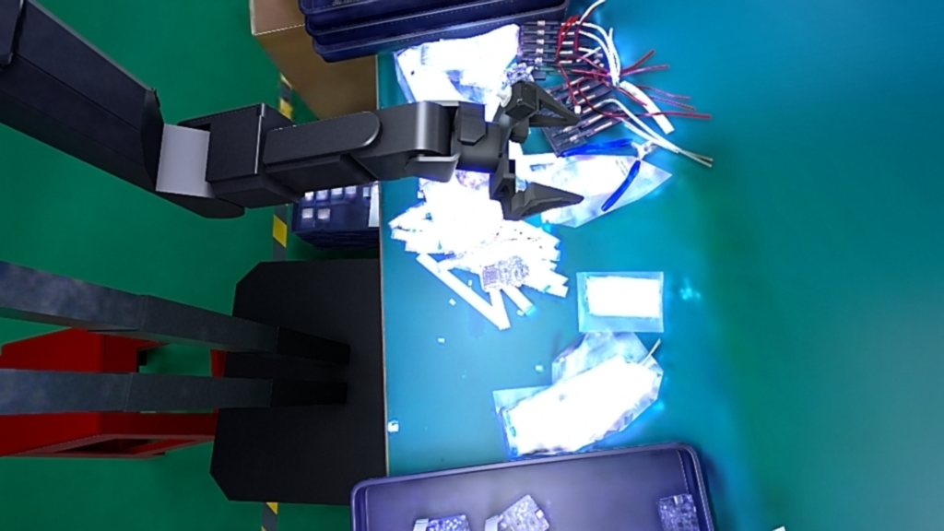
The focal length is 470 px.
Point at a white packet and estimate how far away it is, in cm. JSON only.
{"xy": [605, 297], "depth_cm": 59.3}
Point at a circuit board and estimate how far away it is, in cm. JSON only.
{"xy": [671, 514], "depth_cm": 51.6}
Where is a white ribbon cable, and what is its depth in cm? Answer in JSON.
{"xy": [484, 222], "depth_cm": 62.8}
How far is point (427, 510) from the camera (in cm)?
55.7
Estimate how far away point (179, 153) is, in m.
0.566
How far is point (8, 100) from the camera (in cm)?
35.5
